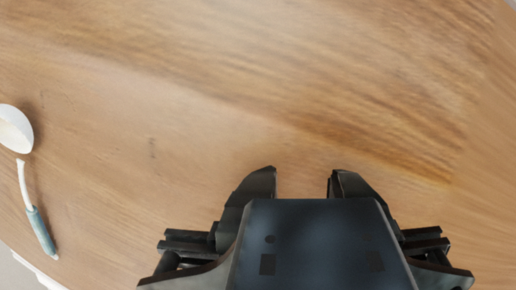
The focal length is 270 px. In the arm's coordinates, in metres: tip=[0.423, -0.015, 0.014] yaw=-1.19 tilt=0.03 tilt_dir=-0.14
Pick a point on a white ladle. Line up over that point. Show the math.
White ladle: pixel (18, 132)
Spot straight below the gripper: (299, 166)
Error right in the image ≈ -0.213 m
Error up in the image ≈ 0.027 m
Image right, in the arm's axes = (cos(yaw), sin(yaw)) = (cos(-1.19), sin(-1.19)) = (0.372, -0.928)
Image up, in the arm's axes = (-sin(yaw), cos(yaw)) = (0.928, 0.372)
Move = error right * image right + error up * image up = -0.213 * (0.372, -0.928) + 0.027 * (0.928, 0.372) = (-0.054, 0.208) m
New position = tip + move = (0.423, -0.015) + (-0.054, 0.208) = (0.369, 0.193) m
Distance to move = sqrt((-0.054)^2 + 0.208^2) = 0.215 m
Lined up to begin with (within 0.02 m)? 0.215 >= 0.02, so no
